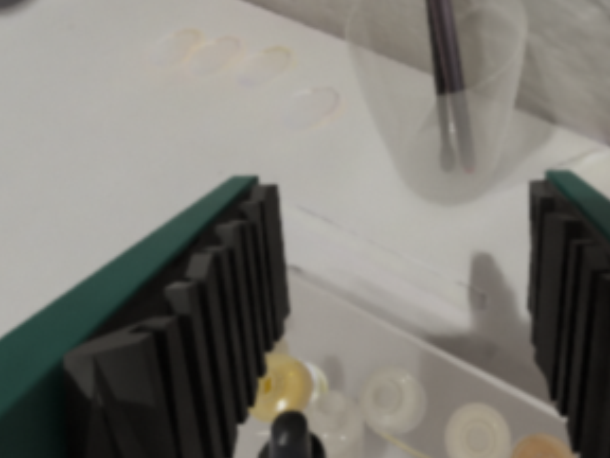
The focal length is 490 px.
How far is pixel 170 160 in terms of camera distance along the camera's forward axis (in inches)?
12.94

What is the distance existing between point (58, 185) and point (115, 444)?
1.099 ft

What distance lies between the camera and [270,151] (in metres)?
0.308

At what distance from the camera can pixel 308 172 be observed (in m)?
0.294

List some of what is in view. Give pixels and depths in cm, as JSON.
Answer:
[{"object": "small milky white bottle", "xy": [477, 446], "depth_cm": 20.7}]

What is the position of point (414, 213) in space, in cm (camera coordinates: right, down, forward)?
(6.2, -1.0, 26.2)

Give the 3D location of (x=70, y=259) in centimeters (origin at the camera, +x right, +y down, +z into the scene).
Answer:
(-12.4, 1.4, 32.1)

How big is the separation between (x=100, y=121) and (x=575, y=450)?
14.15 inches

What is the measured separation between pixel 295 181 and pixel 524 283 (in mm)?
142

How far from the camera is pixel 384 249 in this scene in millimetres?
261

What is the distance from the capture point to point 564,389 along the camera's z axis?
0.054 meters

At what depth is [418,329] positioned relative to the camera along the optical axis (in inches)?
9.43

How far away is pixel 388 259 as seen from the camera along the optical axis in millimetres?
258

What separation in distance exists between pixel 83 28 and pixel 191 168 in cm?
17.0

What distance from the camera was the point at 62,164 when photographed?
1.159 feet
